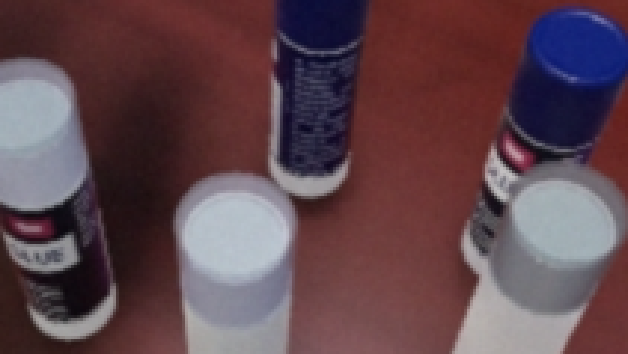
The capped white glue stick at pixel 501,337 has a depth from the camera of 25.7 cm.
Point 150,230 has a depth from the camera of 33.0 cm.
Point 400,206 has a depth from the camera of 33.9 cm.
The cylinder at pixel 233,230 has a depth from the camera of 22.1 cm.
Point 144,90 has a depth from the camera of 36.0 cm.
